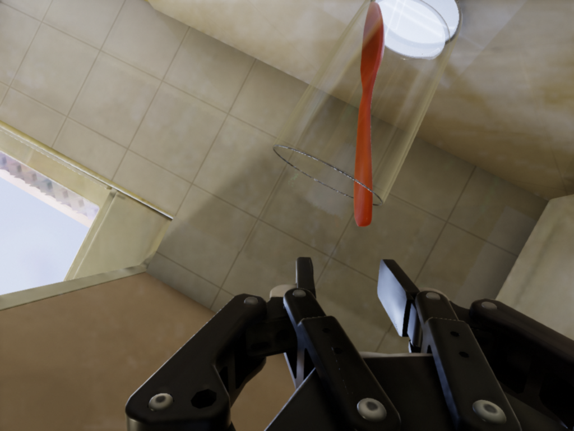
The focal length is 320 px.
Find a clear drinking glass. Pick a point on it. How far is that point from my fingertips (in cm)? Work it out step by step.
Where the fingertips would meet: at (343, 274), depth: about 17.0 cm
Clear drinking glass: at (361, 82), depth: about 18.2 cm
Ahead = object depth - fingertip depth = 18.2 - 17.0 = 1.2 cm
Right of the fingertips: about 1.3 cm
Down from the fingertips: about -10.9 cm
Straight-line distance = sqrt(ahead^2 + right^2 + down^2) = sqrt(1.2^2 + 1.3^2 + (-10.9)^2) = 11.0 cm
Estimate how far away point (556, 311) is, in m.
0.263
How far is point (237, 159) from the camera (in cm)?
43.4
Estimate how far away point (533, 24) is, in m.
0.185
